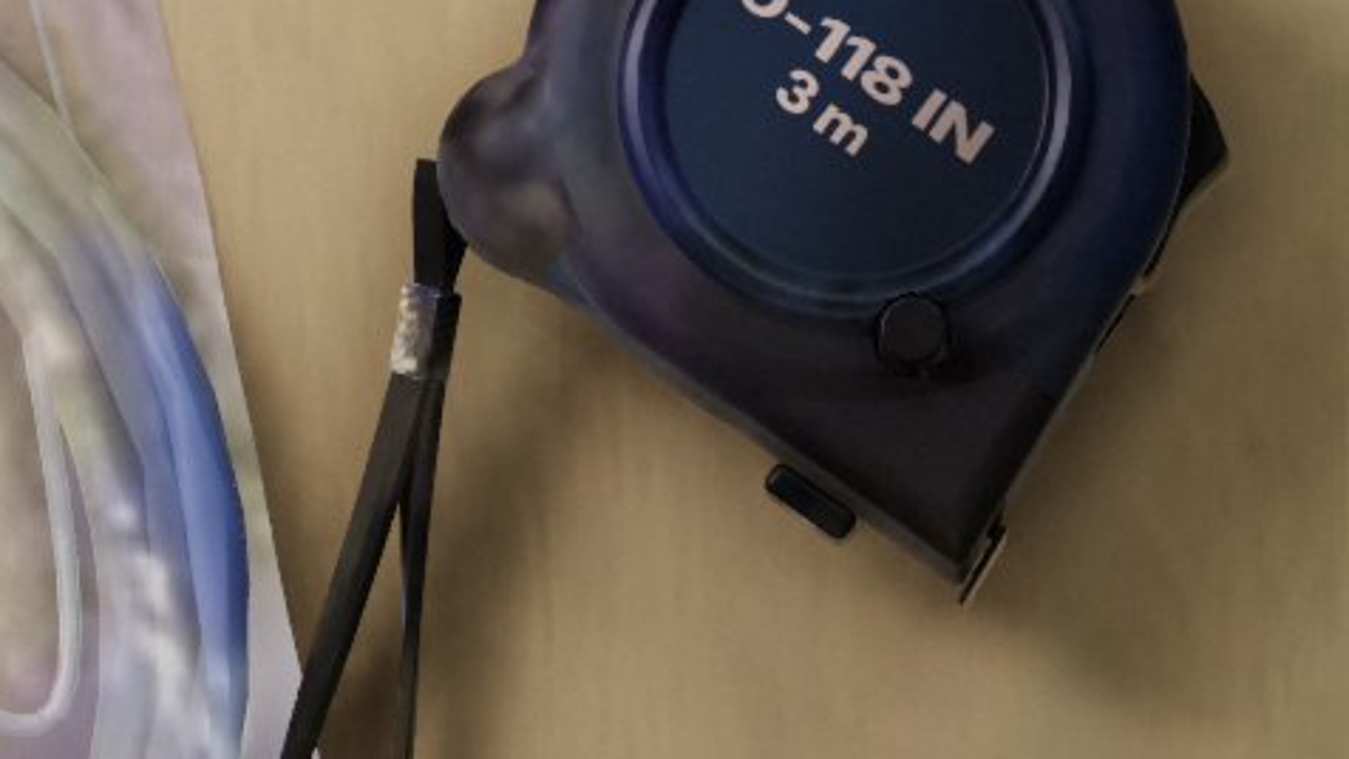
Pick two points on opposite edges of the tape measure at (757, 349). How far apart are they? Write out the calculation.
Real span ≈ 6.0 cm
Endpoints: (436, 158), (1011, 500)
Span in the image = √((1011 - 436)² + (500 - 158)²) = 669 px
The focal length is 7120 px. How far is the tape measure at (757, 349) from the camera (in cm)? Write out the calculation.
Distance = focal length · real span / span in the image = 7120 · 6.0 / 669 = 63.9 cm
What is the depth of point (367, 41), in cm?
67.2
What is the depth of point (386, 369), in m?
0.665
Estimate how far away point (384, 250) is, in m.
0.668
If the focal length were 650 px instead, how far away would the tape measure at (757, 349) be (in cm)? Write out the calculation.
Distance = focal length · real span / span in the image = 650 · 6.0 / 669 = 5.8 cm
